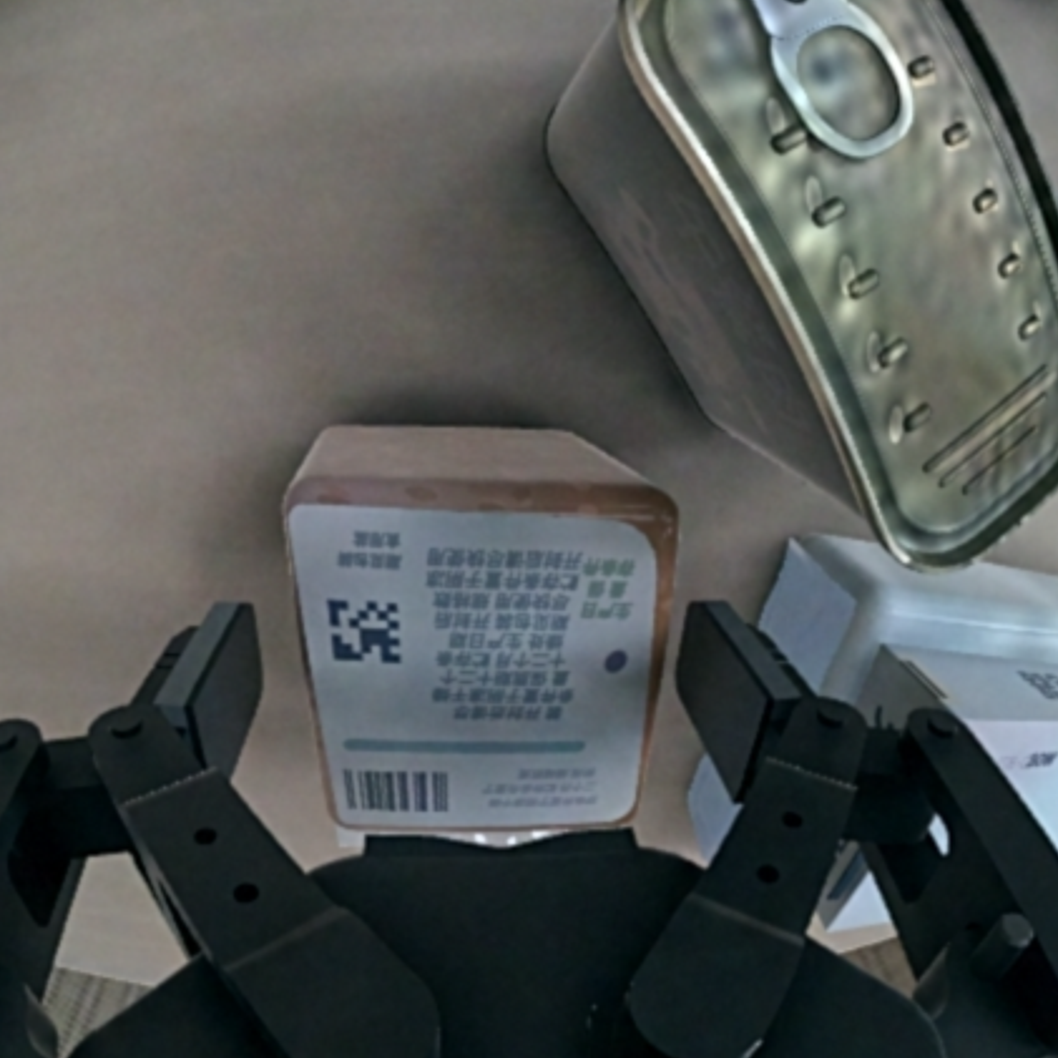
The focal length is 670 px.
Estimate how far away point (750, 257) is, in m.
0.069
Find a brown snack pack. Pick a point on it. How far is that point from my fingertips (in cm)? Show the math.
Where the fingertips would meet: pixel (472, 630), depth ~ 13.5 cm
Brown snack pack: pixel (463, 569), depth ~ 11.2 cm
Ahead = object depth - fingertip depth = 11.2 - 13.5 = -2.3 cm
Right of the fingertips ~ -0.3 cm
Down from the fingertips ~ -1.4 cm
Total distance = sqrt(ahead**2 + right**2 + down**2) = sqrt((-2.3)**2 + (-0.3)**2 + (-1.4)**2) = 2.7 cm
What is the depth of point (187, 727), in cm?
9.3
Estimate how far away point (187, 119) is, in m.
0.130
